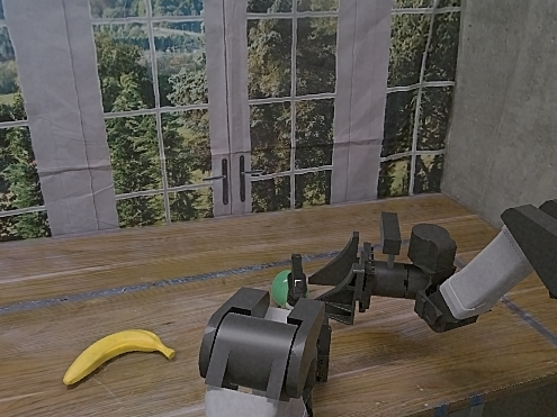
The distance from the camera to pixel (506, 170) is 1.4 metres.
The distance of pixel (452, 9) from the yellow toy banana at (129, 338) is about 1.2 metres.
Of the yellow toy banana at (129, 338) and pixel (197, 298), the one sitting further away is pixel (197, 298).
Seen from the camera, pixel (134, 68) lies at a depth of 1.2 metres.
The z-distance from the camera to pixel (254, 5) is 1.2 metres.
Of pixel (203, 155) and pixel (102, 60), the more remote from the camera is pixel (203, 155).
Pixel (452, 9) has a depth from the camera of 1.4 metres.
